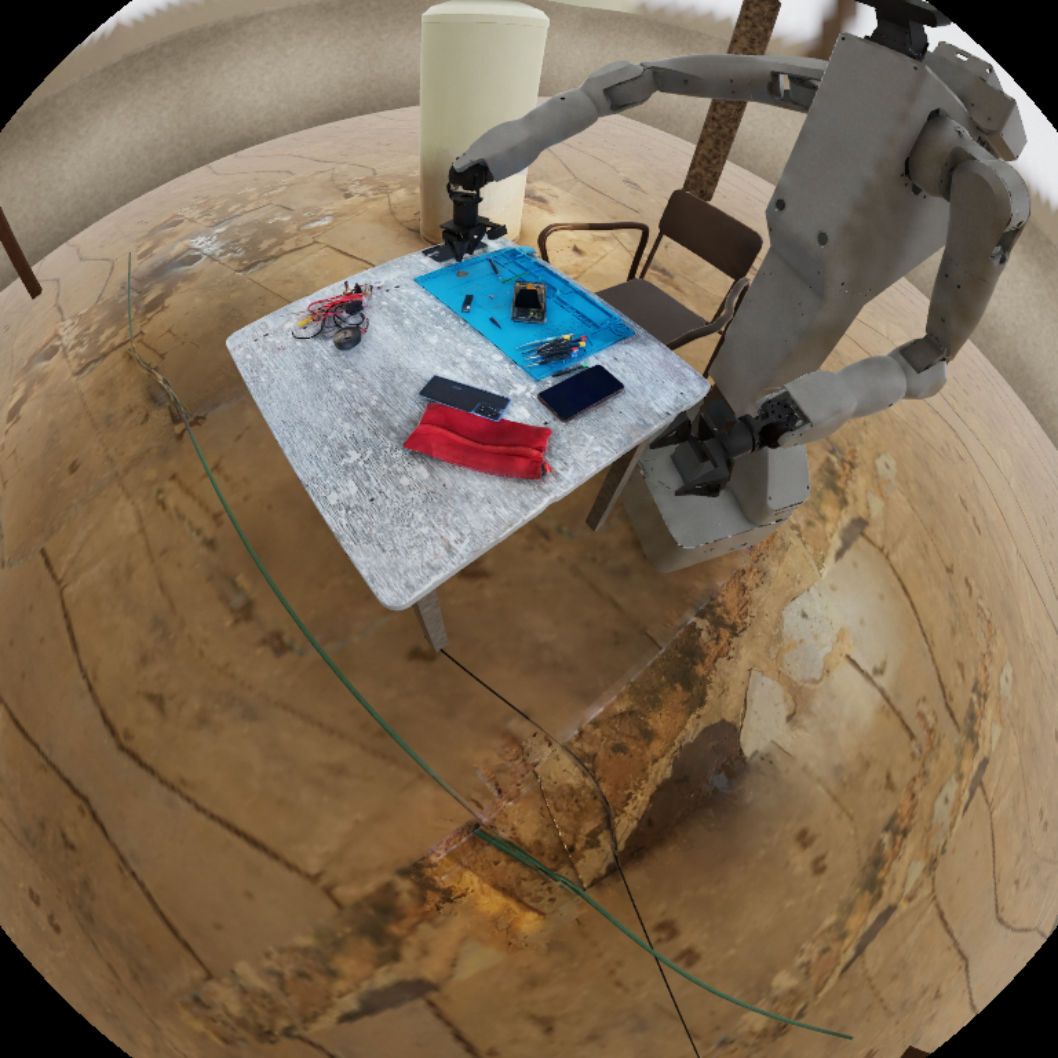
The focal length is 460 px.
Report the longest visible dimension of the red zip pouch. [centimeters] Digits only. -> 21.9
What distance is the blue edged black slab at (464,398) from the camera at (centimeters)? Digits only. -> 80.3
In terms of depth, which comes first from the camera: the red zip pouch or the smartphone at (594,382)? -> red zip pouch
